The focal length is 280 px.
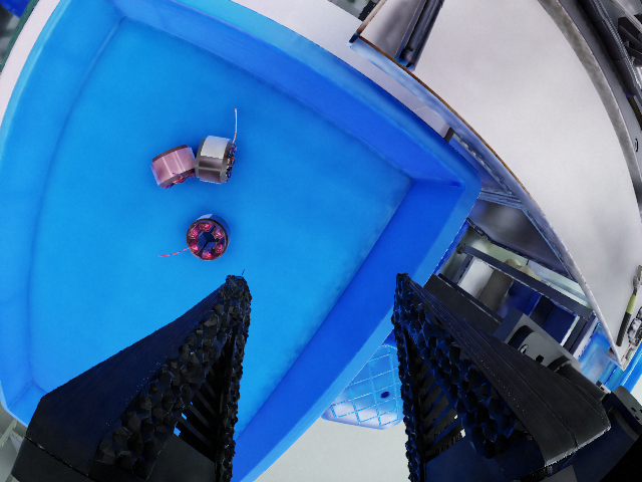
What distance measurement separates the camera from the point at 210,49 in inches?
7.30

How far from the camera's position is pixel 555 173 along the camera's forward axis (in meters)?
0.144

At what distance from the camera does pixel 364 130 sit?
207 millimetres

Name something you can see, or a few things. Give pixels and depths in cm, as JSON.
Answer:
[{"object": "green handled side cutters", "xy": [636, 283], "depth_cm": 21.5}, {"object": "red wound stator", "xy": [225, 235], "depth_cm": 21.7}, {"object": "copper wound stator", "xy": [211, 169], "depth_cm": 18.8}]

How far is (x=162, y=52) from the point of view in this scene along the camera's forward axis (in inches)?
7.16

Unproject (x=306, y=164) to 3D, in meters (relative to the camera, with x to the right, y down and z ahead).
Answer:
(-0.012, -0.065, 0.234)

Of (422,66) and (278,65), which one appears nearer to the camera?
(422,66)

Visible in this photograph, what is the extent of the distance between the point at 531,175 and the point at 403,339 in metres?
0.138

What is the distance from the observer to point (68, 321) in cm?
22.8

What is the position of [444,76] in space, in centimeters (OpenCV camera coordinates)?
(6.2, -8.2, 11.6)

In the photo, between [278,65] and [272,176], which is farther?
[272,176]

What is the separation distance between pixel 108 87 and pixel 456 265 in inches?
49.28

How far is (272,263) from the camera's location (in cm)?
25.2

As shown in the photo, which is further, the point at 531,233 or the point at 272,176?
the point at 531,233

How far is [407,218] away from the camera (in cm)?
23.6

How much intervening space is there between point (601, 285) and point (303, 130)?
353mm

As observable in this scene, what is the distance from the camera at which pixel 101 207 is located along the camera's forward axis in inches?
8.20

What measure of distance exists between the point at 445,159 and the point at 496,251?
4.010ft
